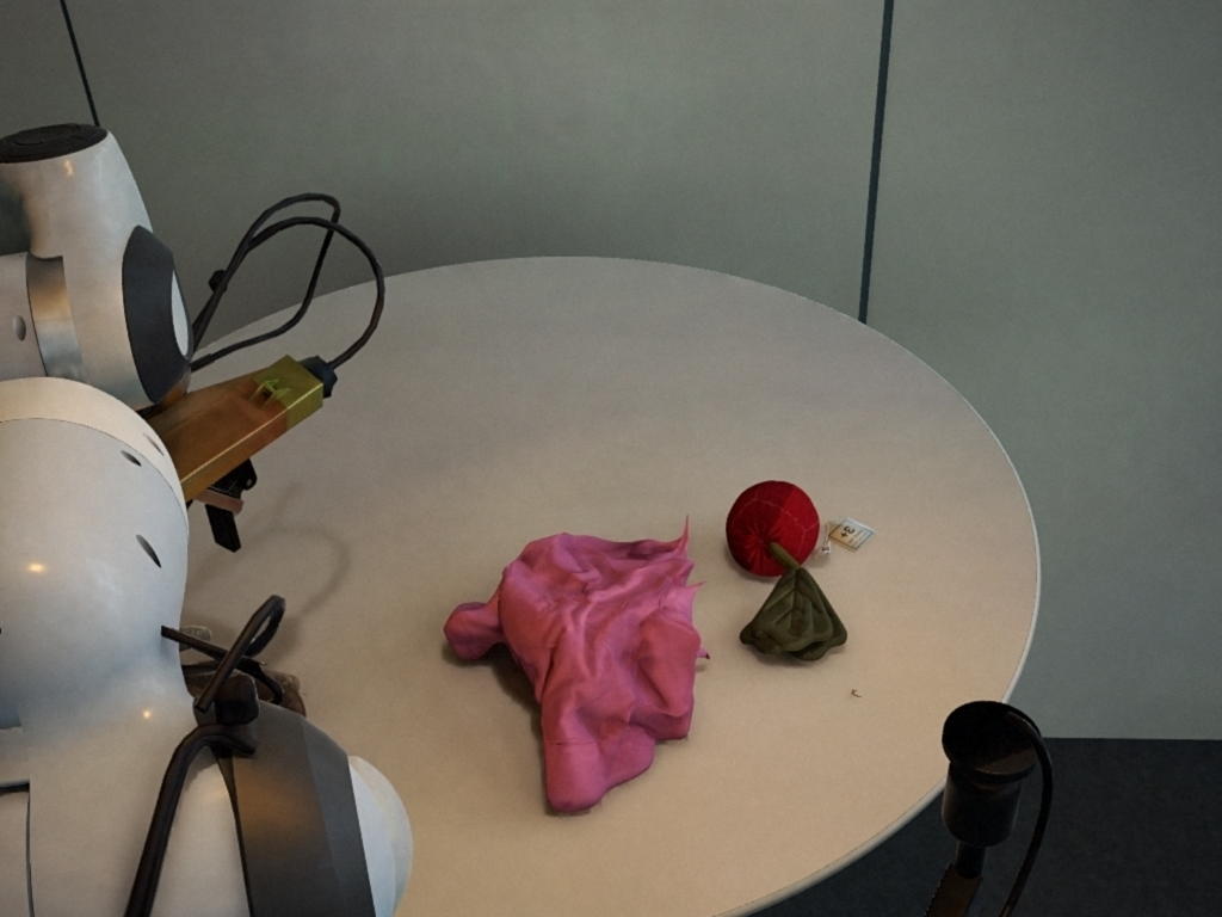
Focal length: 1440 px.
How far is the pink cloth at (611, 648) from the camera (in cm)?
115.4
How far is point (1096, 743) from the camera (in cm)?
247.0
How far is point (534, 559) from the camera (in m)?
1.143
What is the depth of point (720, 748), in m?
1.082
